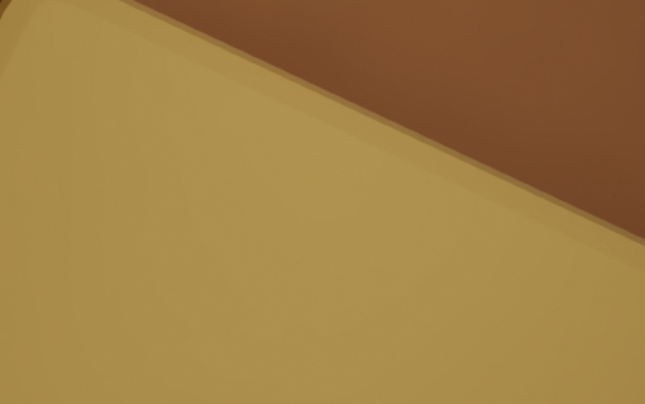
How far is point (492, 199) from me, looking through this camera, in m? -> 2.1 meters.
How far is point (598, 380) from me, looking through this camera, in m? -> 2.1 meters.
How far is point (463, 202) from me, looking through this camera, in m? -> 2.1 meters.
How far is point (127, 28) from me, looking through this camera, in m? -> 2.1 meters.
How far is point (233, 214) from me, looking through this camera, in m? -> 2.0 meters.
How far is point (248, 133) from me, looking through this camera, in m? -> 2.1 meters.
